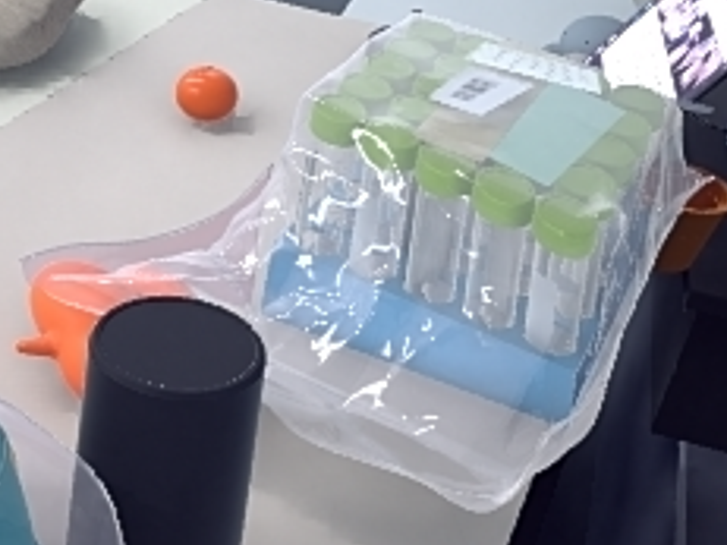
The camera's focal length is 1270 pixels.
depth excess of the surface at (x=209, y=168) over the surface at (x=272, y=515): 28.6 cm
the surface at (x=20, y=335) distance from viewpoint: 64.1 cm
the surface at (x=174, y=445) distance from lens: 42.6 cm
